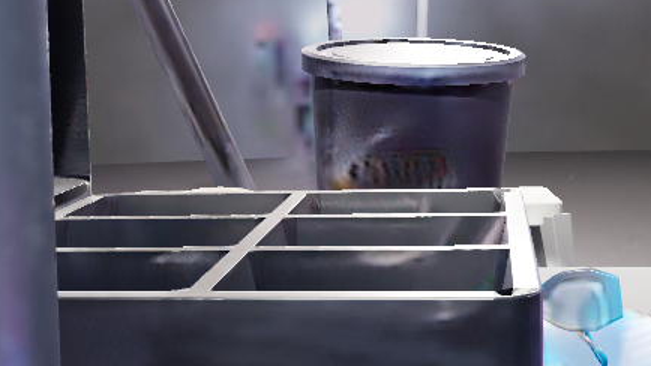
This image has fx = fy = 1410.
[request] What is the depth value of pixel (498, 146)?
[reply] Estimated at 56.8 cm.
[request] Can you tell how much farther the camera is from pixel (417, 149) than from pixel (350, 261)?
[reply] That's about 17.4 cm.
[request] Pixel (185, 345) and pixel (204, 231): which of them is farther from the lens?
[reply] Pixel (204, 231), by depth.
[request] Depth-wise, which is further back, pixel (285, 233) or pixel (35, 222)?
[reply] My answer is pixel (285, 233).
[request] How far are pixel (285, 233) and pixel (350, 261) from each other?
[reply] The distance is about 6.5 cm.
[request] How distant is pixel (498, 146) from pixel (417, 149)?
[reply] I get 3.9 cm.
